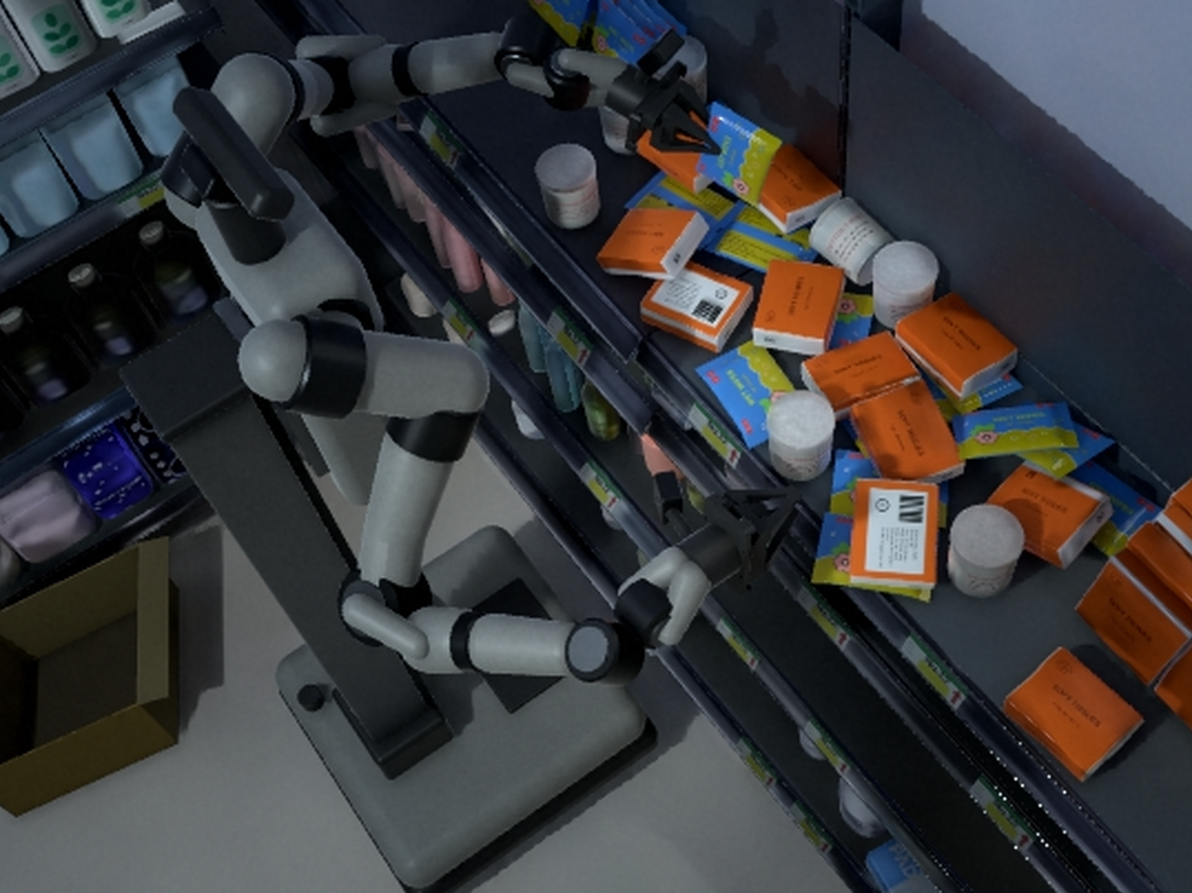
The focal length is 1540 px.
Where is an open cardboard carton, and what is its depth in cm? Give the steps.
Pixel: (43, 730)
Edges: (36, 594), (117, 771)
Span in pixels = sqrt((117 - 36)^2 + (771 - 594)^2) = 195 px
True span: about 34.4 cm
Distance from the camera = focal length * true span / span in pixels = 1540 * 34.4 / 195 = 271.7 cm
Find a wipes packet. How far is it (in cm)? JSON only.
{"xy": [834, 524], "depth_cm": 171.6}
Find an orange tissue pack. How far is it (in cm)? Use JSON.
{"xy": [847, 364], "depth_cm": 178.1}
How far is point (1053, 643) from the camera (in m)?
1.630
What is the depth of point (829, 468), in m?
1.762
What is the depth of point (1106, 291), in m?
1.550
